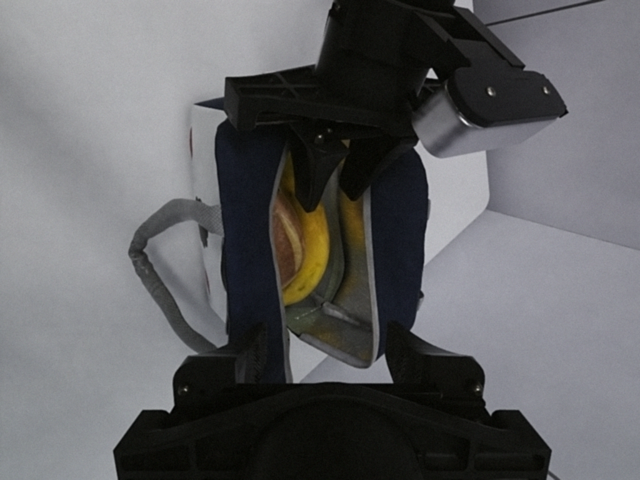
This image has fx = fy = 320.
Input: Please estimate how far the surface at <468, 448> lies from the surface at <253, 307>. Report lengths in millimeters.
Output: 158 millimetres
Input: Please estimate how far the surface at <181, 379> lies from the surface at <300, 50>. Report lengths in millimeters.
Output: 378 millimetres
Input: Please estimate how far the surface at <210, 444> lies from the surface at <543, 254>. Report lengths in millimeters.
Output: 667 millimetres
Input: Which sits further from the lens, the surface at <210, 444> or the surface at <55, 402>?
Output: the surface at <55, 402>
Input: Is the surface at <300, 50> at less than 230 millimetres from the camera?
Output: no
